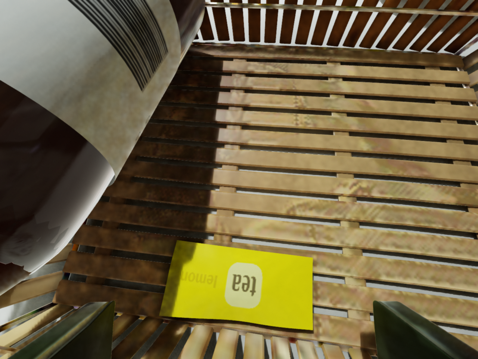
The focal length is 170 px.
In this image, how far are the gripper's fingertips from the small yellow box at (289,295)? I need it in centimetres. Return JSON.
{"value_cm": 2}
In this image, how far are the gripper's fingertips from the spot at (134,232)? I need it in centimetres. Return JSON.
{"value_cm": 7}
In this image, how far are the gripper's fingertips from the slatted basket at (341,336)? I need it in centimetres. Return JSON.
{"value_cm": 5}
